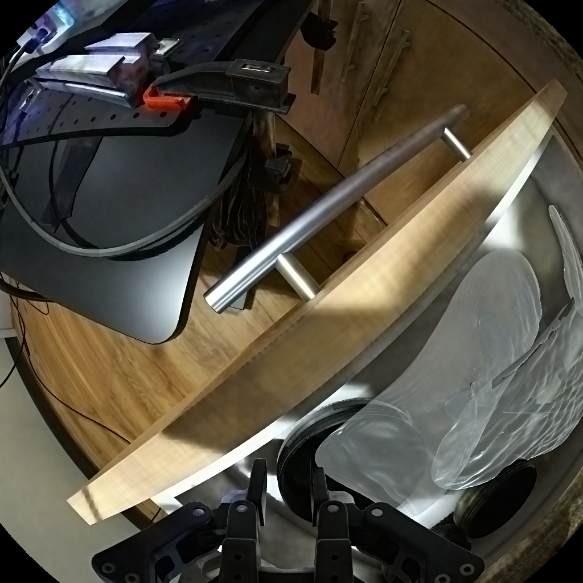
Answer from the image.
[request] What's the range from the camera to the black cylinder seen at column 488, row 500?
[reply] 14.1 cm
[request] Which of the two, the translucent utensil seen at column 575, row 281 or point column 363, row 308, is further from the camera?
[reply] the translucent utensil seen at column 575, row 281
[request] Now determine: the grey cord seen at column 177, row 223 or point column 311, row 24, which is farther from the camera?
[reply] point column 311, row 24
